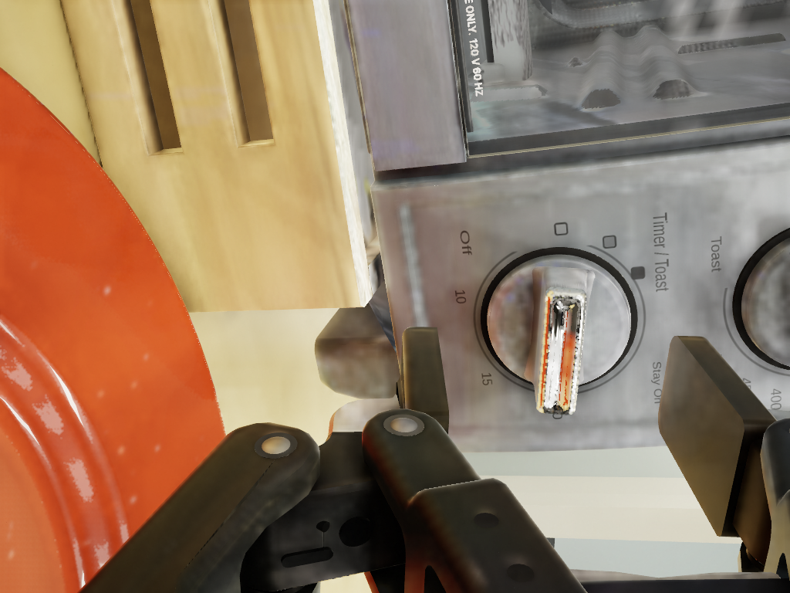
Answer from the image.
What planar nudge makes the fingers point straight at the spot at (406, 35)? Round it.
Left by 3 centimetres; up by 6 centimetres
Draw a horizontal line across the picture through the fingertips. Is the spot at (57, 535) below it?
Yes
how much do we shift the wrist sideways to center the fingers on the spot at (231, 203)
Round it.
Left by 7 centimetres
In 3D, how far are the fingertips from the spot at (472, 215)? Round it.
5 centimetres
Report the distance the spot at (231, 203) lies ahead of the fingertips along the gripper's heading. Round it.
5 centimetres
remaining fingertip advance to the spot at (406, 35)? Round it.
4 centimetres
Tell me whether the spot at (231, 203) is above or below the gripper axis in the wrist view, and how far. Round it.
Up by 2 centimetres
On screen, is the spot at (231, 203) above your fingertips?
Yes
